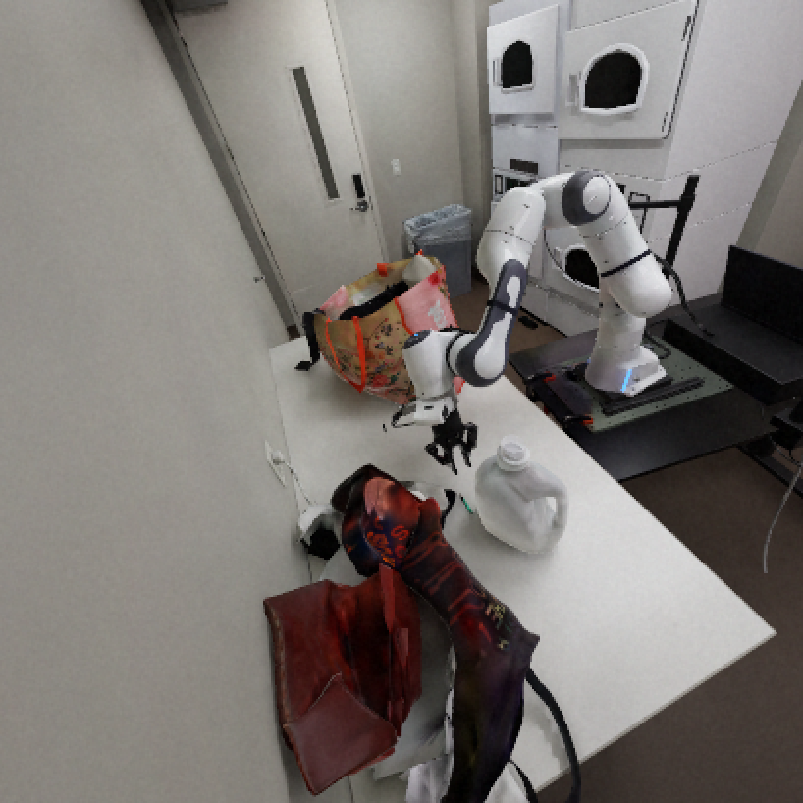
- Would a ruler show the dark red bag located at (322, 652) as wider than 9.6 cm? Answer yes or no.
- yes
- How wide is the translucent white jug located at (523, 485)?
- 21.9 cm
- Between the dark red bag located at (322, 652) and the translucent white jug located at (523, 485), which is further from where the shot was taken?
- the translucent white jug
